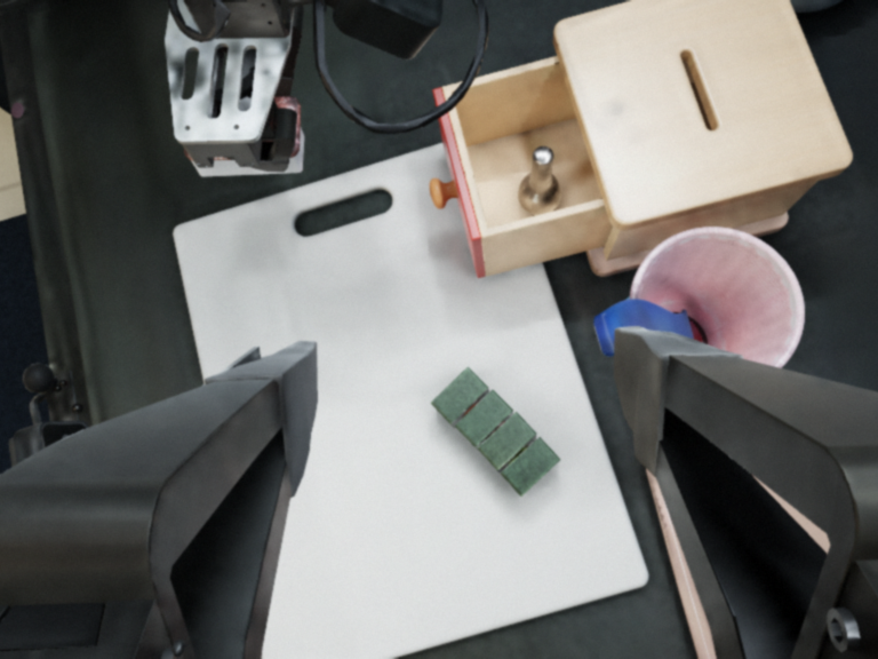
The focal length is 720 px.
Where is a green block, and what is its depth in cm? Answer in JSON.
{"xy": [500, 442], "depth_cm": 48.4}
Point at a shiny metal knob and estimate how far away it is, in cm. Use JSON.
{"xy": [539, 184], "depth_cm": 51.5}
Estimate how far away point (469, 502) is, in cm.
51.5
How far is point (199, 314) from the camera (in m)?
0.565
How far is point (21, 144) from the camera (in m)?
0.623
